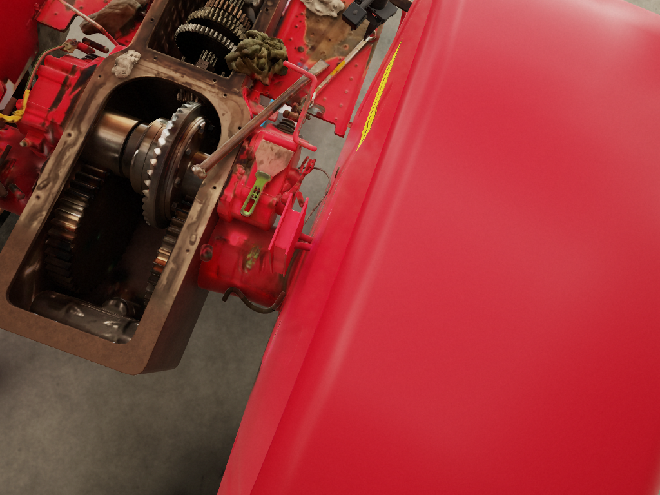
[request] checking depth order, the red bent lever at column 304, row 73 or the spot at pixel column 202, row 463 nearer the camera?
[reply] red bent lever at column 304, row 73
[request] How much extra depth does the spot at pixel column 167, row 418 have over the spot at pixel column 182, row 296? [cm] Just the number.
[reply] 71.4
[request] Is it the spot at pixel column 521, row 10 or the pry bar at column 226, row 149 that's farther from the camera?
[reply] pry bar at column 226, row 149
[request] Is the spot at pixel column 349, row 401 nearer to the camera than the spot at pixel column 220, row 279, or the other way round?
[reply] spot at pixel column 349, row 401
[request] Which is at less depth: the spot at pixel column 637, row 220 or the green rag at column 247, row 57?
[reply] spot at pixel column 637, row 220
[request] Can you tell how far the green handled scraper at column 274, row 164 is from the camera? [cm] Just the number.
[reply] 116.7
